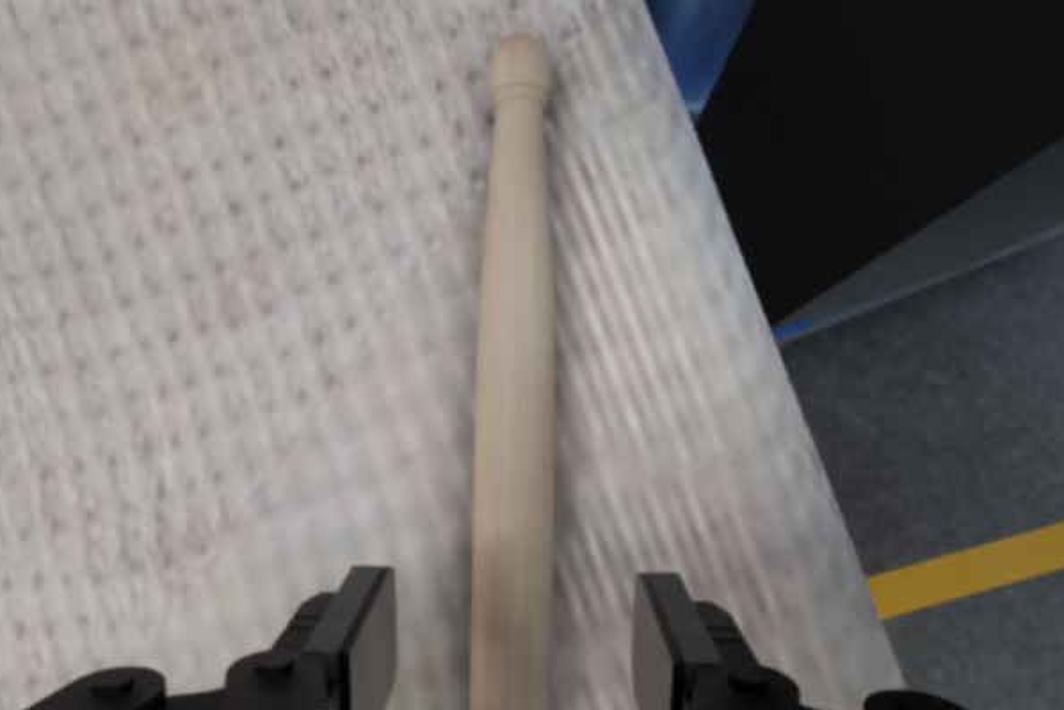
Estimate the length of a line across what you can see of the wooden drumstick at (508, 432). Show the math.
Actual size ≈ 1.7 cm
Edges: (475, 432), (554, 434)
Size in pixels = √((554 - 475)² + (434 - 432)²) = 79 px
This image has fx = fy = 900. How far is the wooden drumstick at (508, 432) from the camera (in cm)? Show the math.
Distance from the camera = focal length · actual size / size in pixels = 900 · 1.7 / 79 = 19.4 cm
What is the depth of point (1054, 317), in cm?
92.3
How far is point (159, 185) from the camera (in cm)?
20.9
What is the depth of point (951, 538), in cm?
91.3
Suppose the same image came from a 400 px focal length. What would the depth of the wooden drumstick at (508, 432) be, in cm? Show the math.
Distance from the camera = focal length · actual size / size in pixels = 400 · 1.7 / 79 = 8.6 cm
